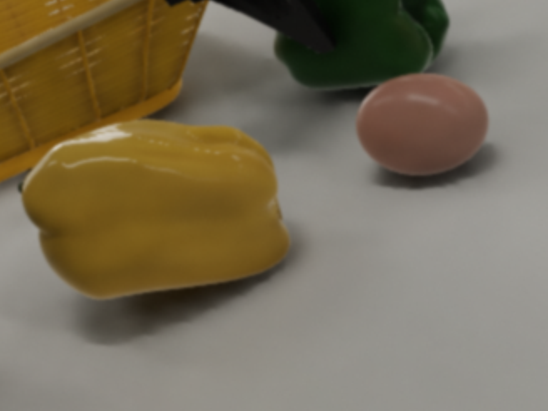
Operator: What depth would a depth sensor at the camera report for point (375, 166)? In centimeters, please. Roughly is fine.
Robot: ~50 cm
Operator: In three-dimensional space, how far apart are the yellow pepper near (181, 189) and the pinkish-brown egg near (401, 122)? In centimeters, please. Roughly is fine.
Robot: ~10 cm
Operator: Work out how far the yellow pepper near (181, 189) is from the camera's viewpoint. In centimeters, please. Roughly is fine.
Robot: ~41 cm
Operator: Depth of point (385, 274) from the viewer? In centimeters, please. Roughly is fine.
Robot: ~41 cm
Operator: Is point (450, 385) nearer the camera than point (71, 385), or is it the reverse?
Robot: point (450, 385)
